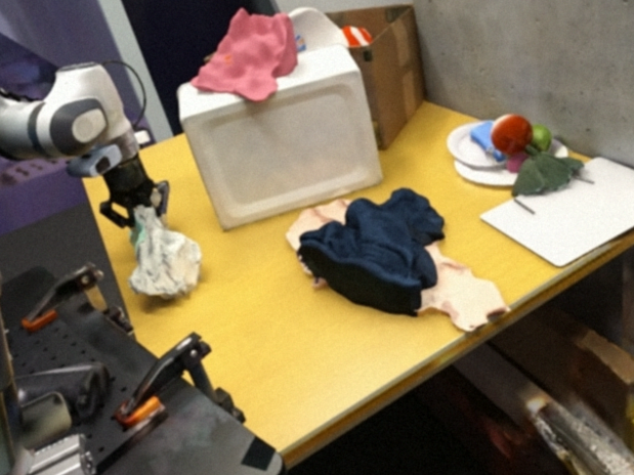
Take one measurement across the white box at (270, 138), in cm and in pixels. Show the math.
Physical size ≈ 36.1 cm
Edges: (194, 160), (369, 111)
Apparent size = √((369 − 194)² + (160 − 111)²) = 182 px
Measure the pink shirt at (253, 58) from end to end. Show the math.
Physical size ≈ 19.2 cm
Edges: (230, 94), (283, 13)
Apparent size = √((283 − 230)² + (94 − 13)²) = 97 px
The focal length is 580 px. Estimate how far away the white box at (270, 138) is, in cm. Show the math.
Depth = focal length × physical size ÷ apparent size = 580 × 36.1 ÷ 182 = 115.0 cm
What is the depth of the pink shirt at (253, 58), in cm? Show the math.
Depth = focal length × physical size ÷ apparent size = 580 × 19.2 ÷ 97 = 114.8 cm
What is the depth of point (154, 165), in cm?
163.5
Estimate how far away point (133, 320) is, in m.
1.009
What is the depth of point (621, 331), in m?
1.300
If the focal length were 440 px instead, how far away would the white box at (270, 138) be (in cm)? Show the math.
Depth = focal length × physical size ÷ apparent size = 440 × 36.1 ÷ 182 = 87.3 cm
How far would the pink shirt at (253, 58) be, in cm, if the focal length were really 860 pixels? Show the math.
Depth = focal length × physical size ÷ apparent size = 860 × 19.2 ÷ 97 = 170.2 cm
